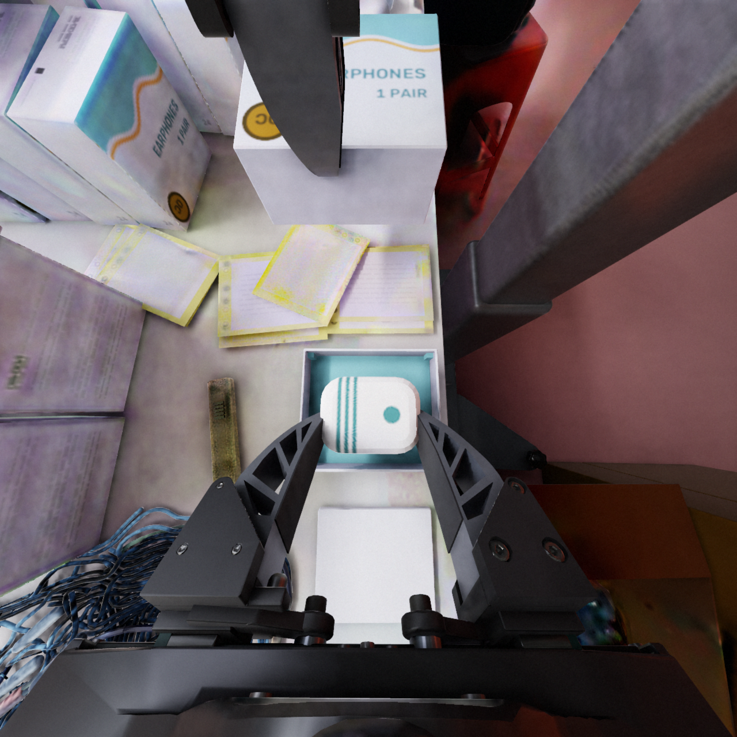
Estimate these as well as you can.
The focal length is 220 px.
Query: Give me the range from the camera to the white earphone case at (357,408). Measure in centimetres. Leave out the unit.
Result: 12.6
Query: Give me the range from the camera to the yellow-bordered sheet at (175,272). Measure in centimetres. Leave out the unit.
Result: 21.4
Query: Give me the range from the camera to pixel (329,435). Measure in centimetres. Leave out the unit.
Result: 12.4
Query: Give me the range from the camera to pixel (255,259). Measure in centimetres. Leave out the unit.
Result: 21.3
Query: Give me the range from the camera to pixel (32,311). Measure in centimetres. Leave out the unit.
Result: 14.0
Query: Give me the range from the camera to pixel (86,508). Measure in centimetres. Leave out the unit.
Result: 16.8
